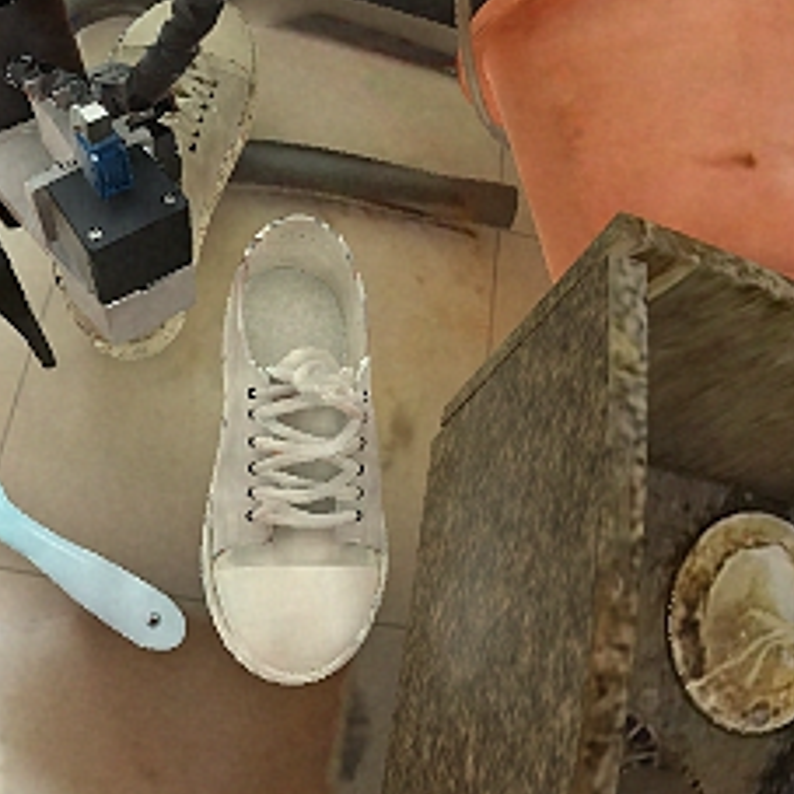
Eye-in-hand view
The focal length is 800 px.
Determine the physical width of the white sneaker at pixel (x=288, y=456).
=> 8.5 cm
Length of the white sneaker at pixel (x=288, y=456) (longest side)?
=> 25.9 cm
